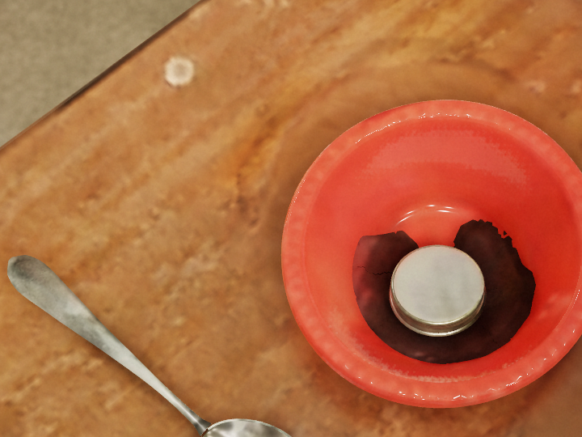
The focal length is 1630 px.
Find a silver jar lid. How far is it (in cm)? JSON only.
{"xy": [442, 273], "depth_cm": 76.2}
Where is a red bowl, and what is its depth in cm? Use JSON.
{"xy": [394, 164], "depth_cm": 77.3}
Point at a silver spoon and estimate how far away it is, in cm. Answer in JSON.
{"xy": [35, 287], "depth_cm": 79.5}
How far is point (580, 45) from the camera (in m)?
0.817
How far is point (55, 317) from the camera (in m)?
0.788
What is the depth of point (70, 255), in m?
0.802
